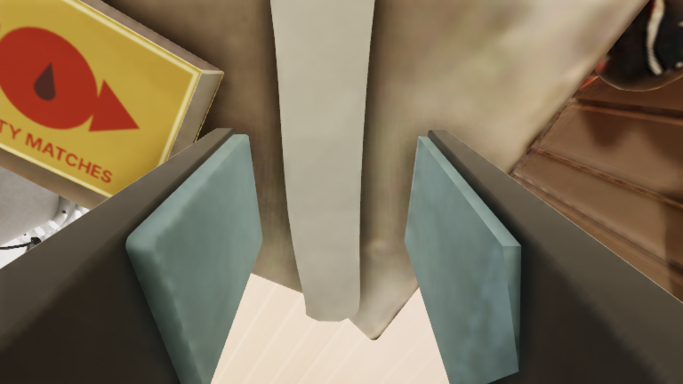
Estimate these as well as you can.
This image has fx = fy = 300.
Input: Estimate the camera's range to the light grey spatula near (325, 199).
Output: Approximately 75 millimetres
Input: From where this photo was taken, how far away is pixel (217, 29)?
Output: Approximately 69 millimetres
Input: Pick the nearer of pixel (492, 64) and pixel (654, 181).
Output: Pixel (492, 64)
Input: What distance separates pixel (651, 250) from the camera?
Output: Approximately 413 millimetres
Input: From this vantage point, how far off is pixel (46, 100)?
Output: Approximately 61 millimetres
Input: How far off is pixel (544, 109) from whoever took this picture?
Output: Approximately 76 millimetres
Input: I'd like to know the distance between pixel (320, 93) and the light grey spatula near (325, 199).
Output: Approximately 25 millimetres
